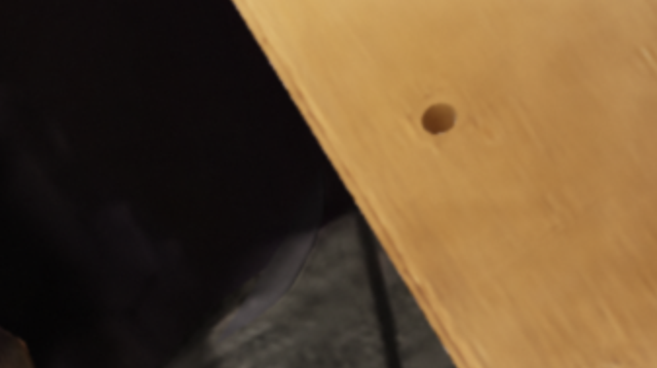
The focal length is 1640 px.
Input: How far apart, point to point, are point (453, 349) and point (96, 184) in mm? Number only.
Output: 896
Input: Could you estimate how far point (429, 108) is from the camera in mm? Number only.
Output: 372
Input: Point (355, 164) is how far from point (270, 104) in mm? Number only.
Output: 888
Input: depth from camera for point (453, 349)
Answer in mm. Number only.
Output: 340
